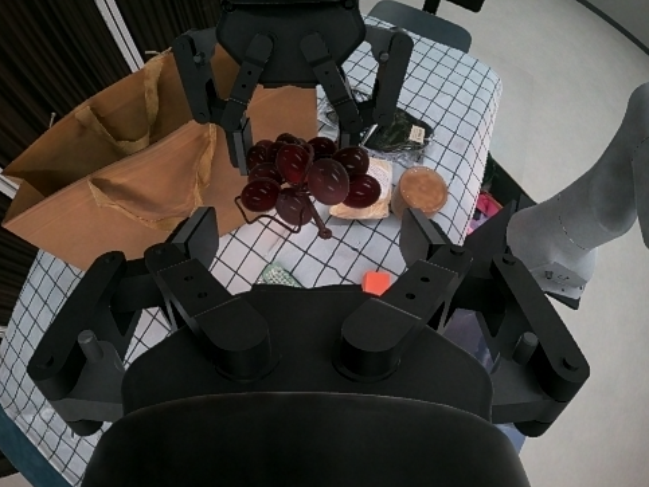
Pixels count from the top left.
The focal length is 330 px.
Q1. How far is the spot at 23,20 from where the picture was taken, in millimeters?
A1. Around 381mm.

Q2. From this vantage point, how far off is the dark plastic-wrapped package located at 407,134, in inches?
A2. The dark plastic-wrapped package located at 407,134 sits about 23.0in away.

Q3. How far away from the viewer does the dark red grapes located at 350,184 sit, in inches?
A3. It's 6.6in away.

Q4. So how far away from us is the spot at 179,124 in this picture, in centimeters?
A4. Looks like 42.2cm.

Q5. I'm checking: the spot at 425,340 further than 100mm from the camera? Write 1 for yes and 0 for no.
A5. 0

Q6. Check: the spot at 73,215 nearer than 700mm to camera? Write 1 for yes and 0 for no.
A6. 1

